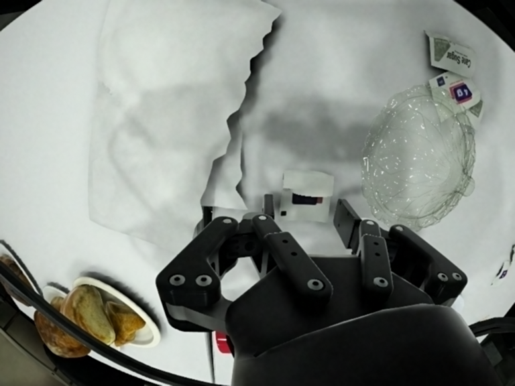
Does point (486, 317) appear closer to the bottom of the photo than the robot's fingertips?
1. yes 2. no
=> 1
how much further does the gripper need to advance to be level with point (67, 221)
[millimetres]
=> 5 millimetres
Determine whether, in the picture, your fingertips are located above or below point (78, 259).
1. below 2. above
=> 2
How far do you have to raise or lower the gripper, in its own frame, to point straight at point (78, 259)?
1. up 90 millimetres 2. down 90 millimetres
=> 2
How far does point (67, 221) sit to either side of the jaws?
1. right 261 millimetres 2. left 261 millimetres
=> 2
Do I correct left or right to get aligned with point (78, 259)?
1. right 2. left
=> 2
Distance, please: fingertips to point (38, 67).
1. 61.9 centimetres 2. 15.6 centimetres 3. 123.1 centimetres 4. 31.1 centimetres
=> 4
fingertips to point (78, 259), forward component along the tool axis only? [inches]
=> 0.2 inches
